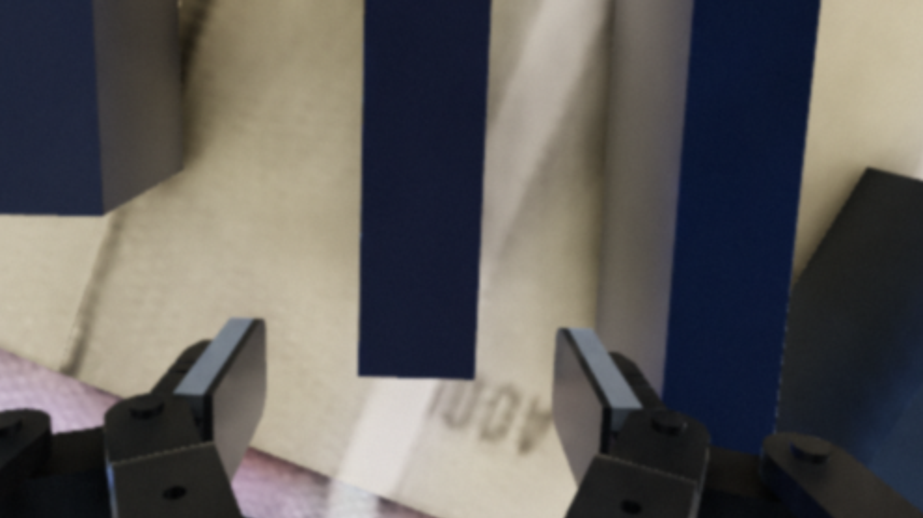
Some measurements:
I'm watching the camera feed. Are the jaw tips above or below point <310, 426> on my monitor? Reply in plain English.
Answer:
In the 2D image, the jaw tips are above point <310, 426>.
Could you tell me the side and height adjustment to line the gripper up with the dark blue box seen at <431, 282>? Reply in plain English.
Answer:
Move the gripper 0.5 centimetres to the right and 0.2 centimetres up.
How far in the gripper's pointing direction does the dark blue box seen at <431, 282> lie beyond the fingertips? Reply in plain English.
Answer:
I'd say 5.1 centimetres.
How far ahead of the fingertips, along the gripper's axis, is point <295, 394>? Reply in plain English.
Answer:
12.8 centimetres.
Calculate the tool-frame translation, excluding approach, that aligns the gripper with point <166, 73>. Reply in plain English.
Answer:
To line the gripper up with point <166, 73> in its own frame, it should move 8.8 centimetres to the left and 6.0 centimetres up.
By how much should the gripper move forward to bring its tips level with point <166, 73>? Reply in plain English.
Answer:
Estimated 10.9 centimetres.
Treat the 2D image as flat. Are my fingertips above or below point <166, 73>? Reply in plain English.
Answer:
In the 2D image, the fingertips are below point <166, 73>.
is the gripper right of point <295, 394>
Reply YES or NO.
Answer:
YES
